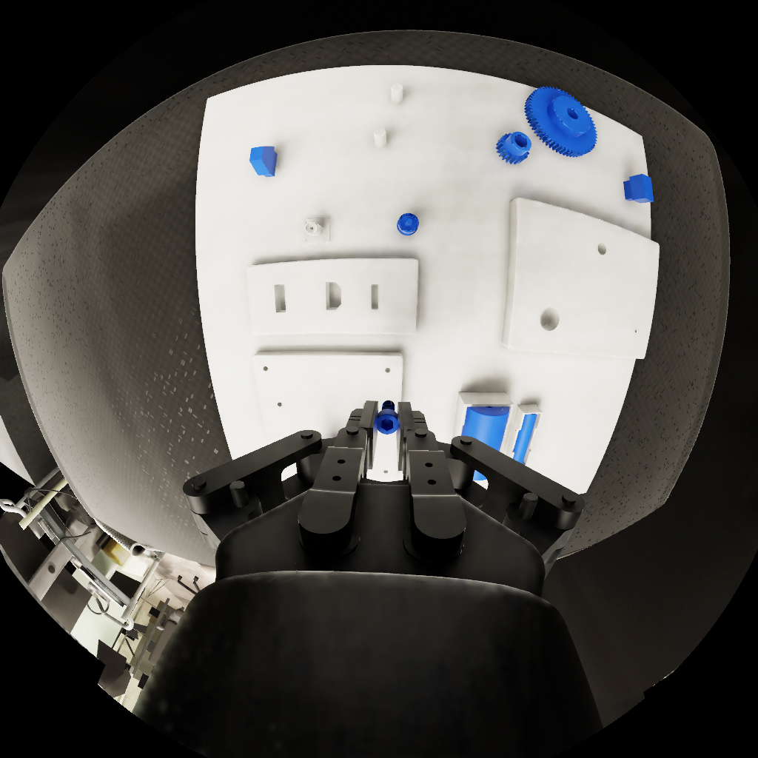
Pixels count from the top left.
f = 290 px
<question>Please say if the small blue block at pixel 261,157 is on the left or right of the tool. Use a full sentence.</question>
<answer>The side of the gripper that the small blue block at pixel 261,157 is on is the left.</answer>
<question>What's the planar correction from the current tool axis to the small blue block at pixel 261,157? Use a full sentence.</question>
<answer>Aligning the claw with the small blue block at pixel 261,157 in the gripper frame takes 8 centimeters to the left and 16 centimeters up.</answer>
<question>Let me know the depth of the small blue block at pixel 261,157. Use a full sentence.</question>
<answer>Seen from the camera, the small blue block at pixel 261,157 lies at a depth of 13 centimeters.</answer>
